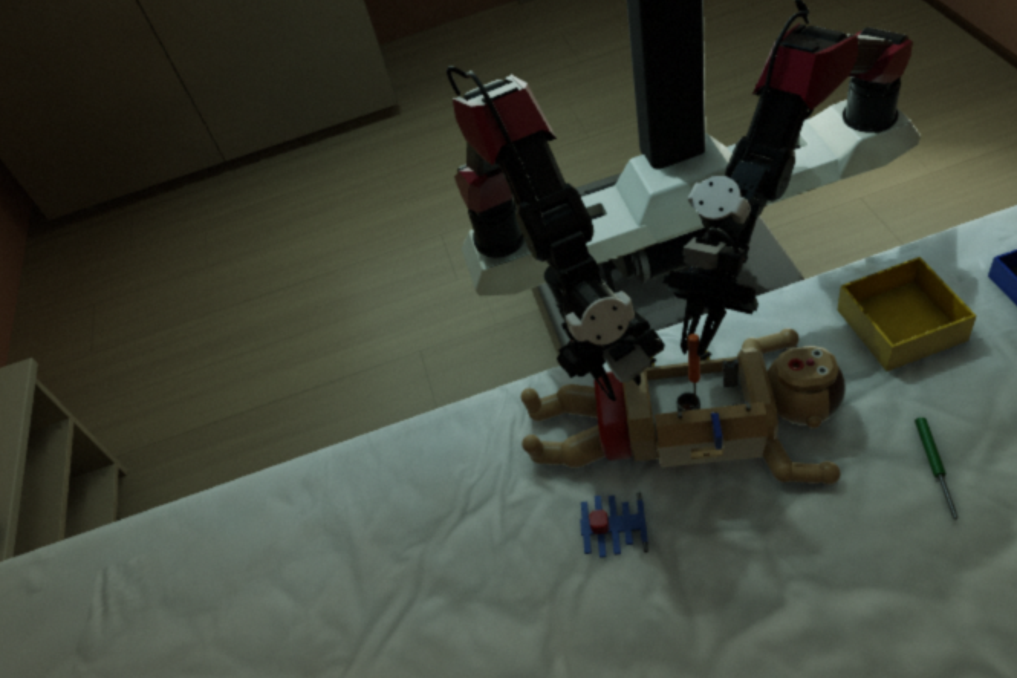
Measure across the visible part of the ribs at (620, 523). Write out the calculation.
Actual span ≈ 8.5 cm
Edge pixels: (581, 528), (645, 521)
Span in pixels = √((645 − 581)² + (528 − 521)²) = 64 px
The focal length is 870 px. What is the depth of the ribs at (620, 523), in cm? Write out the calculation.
Depth = focal length × actual span ÷ span in pixels = 870 × 8.5 ÷ 64 = 115.5 cm
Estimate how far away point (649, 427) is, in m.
1.150
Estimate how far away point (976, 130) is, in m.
2.335
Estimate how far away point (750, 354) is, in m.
1.185
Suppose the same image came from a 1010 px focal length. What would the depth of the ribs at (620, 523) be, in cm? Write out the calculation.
Depth = focal length × actual span ÷ span in pixels = 1010 × 8.5 ÷ 64 = 134.1 cm
